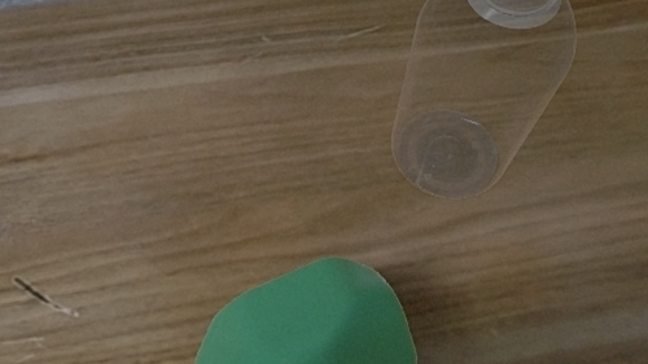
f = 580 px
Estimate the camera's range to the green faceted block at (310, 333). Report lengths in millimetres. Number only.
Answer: 176
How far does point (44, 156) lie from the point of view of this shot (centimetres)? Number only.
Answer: 30.2
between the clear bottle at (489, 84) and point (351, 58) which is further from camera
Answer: point (351, 58)
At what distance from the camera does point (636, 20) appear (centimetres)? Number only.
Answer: 34.5
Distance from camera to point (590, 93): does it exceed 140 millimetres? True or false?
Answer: true
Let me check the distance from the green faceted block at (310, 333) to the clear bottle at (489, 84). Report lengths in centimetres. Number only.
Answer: 10.4
